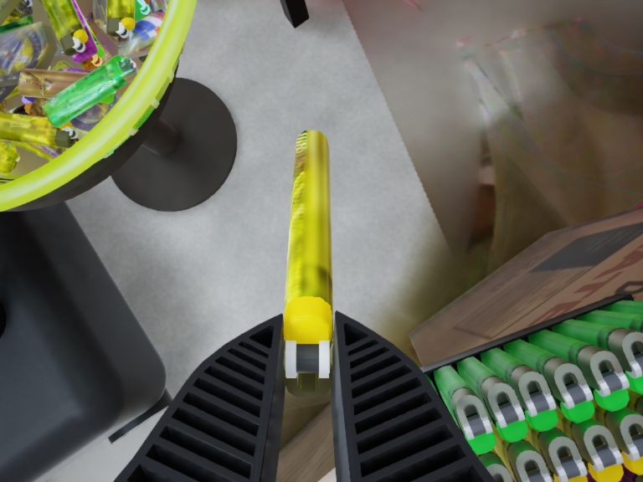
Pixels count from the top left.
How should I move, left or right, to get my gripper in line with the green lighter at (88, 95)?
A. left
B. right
A
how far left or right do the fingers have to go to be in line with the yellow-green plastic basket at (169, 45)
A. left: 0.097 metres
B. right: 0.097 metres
A
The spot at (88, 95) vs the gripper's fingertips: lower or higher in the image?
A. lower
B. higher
B
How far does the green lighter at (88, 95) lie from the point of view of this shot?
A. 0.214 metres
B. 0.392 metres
B
